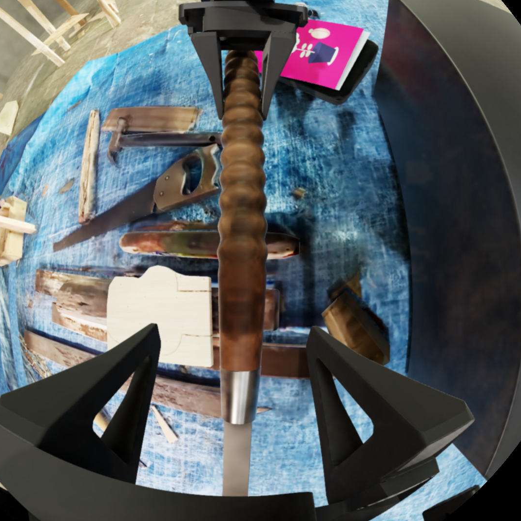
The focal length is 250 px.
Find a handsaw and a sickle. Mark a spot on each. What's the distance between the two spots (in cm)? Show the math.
Handsaw: pixel (175, 184), depth ≈ 42.9 cm
Sickle: pixel (247, 294), depth ≈ 14.2 cm
Offset in the image plane ≈ 16.1 cm
Depth offset = 42.9 - 14.2 = 28.7 cm
Distance = sqrt(offset in the image plane^2 + depth offset^2) = sqrt(16.1^2 + 28.7^2) = 32.9 cm
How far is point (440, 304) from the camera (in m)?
0.185
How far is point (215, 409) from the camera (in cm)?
31.8
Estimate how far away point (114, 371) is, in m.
0.060
